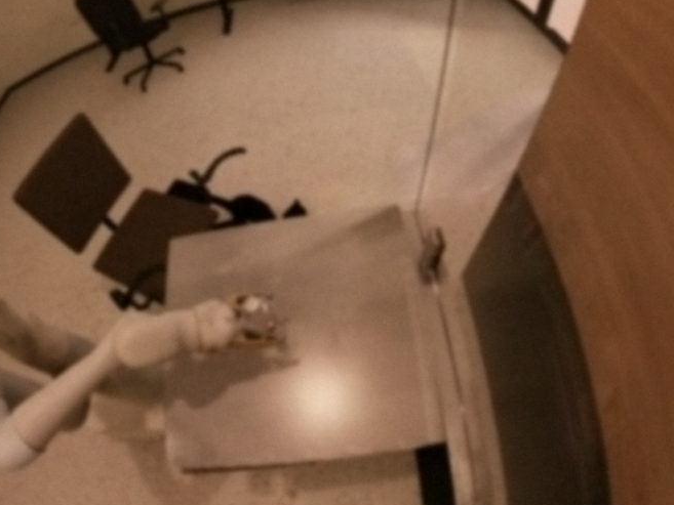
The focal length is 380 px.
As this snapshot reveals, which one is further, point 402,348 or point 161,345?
point 402,348

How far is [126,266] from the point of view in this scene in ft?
4.412

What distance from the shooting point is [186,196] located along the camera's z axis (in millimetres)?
1557

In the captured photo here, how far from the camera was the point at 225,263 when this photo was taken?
0.913m

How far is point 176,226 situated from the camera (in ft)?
4.650

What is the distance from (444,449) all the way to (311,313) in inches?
21.75

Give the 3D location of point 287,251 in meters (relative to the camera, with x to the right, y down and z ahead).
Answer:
(-0.121, -0.003, 0.919)

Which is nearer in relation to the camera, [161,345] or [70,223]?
[161,345]

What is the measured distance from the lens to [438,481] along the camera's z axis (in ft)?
3.278

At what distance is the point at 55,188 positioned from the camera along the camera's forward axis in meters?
1.101

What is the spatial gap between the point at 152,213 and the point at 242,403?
1054 mm

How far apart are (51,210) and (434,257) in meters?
1.311

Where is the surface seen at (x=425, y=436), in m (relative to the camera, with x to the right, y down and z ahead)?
(0.186, 0.374, 0.690)

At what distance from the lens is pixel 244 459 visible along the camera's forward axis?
68.1cm

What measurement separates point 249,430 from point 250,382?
0.107 meters

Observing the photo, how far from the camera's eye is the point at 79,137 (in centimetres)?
113.3
